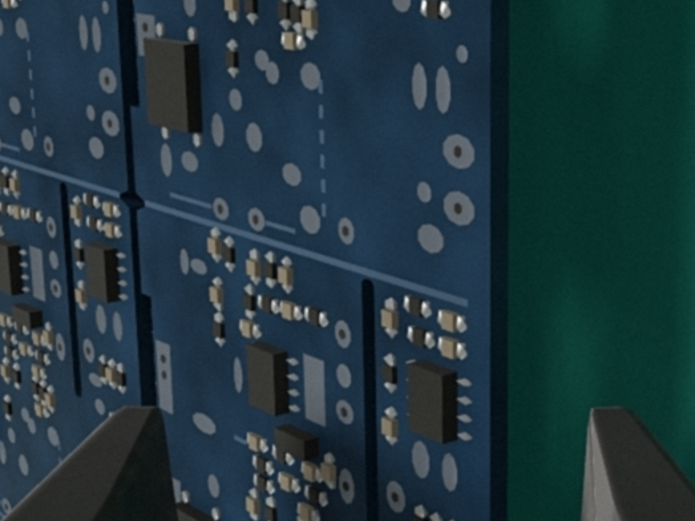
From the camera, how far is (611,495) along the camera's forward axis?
0.098 m

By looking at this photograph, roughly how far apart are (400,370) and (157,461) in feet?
0.061

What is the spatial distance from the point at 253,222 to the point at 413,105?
2.4 centimetres

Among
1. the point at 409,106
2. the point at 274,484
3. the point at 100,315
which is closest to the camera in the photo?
the point at 409,106

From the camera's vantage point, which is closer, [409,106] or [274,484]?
[409,106]

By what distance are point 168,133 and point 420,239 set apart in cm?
3.5

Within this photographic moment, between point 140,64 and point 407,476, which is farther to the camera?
point 140,64

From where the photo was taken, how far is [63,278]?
0.529 ft

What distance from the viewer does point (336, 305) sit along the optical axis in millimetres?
122

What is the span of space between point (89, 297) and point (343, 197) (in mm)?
46

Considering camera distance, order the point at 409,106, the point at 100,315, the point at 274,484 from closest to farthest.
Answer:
the point at 409,106
the point at 274,484
the point at 100,315

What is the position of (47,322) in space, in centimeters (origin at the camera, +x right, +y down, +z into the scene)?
(-3.1, 0.6, 16.6)

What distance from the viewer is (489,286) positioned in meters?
0.107

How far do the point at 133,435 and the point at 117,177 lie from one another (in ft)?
0.148

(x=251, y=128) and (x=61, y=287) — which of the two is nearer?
(x=251, y=128)

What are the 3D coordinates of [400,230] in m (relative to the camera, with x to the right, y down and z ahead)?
(0.004, -0.002, 0.114)

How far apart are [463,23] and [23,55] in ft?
0.222

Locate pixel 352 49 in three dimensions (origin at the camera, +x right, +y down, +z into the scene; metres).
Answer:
(0.000, -0.015, 0.116)

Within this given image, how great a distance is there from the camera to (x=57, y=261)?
0.530ft

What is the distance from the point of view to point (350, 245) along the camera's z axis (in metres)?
0.120

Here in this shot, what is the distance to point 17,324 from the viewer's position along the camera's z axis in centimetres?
17.1

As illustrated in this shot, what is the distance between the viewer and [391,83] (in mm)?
113

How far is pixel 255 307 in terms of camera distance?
132mm
